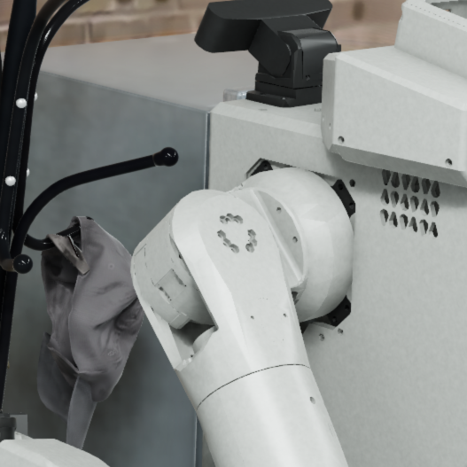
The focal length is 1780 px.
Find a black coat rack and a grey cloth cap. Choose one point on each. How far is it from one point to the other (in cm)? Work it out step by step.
Black coat rack: pixel (6, 105), depth ≈ 205.1 cm
Grey cloth cap: pixel (92, 337), depth ≈ 216.1 cm
Gap across the image ≈ 28.5 cm
Depth gap = 216.1 - 205.1 = 11.0 cm
Total distance = sqrt(gap across the image^2 + depth gap^2) = sqrt(28.5^2 + 11.0^2) = 30.5 cm
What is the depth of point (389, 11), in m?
3.328
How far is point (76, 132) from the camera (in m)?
2.444
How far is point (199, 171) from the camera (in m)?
2.286
